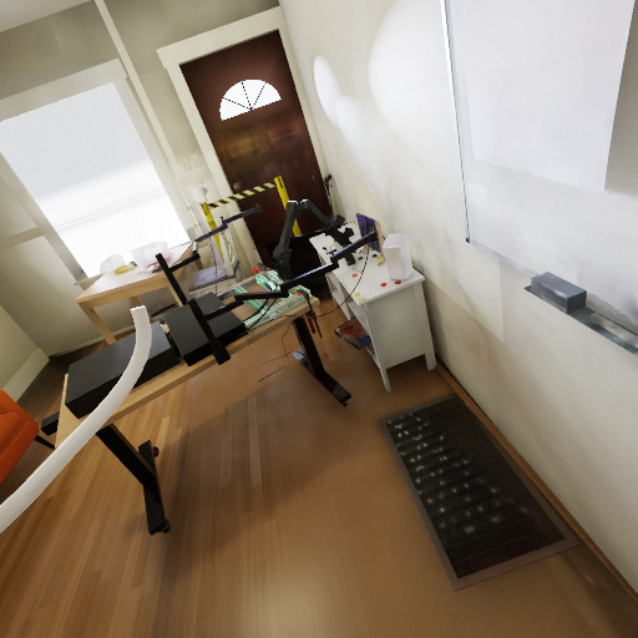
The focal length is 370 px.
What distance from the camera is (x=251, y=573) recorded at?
4.900ft

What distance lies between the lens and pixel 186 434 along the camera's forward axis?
7.605ft

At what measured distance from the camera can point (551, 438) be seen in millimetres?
1255

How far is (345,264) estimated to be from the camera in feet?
7.26

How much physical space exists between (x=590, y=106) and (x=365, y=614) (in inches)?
61.27

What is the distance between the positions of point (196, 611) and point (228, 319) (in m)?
1.18

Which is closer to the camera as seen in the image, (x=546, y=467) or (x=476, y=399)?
(x=546, y=467)

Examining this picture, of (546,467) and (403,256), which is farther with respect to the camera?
(403,256)

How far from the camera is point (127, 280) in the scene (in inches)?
114.53

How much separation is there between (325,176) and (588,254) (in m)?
3.16

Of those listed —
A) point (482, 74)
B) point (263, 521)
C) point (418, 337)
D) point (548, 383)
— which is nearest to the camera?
point (482, 74)

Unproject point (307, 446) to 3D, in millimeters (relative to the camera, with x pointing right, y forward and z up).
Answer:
(-63, 1949, -682)

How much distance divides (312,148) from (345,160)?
0.98 m

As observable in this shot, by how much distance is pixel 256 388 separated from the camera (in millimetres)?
2496

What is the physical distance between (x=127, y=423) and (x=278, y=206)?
2390 mm

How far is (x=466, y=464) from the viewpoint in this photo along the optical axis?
1605mm

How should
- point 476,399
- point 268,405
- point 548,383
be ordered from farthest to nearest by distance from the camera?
point 268,405, point 476,399, point 548,383

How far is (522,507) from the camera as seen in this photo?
139.6cm

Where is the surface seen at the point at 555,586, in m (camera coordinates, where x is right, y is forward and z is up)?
(0.763, 1.180, -0.864)

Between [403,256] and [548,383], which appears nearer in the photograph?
[548,383]

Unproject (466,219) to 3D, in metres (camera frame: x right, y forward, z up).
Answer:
(0.505, 1.248, 0.339)

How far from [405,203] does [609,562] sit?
157.8cm

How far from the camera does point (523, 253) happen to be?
1014mm
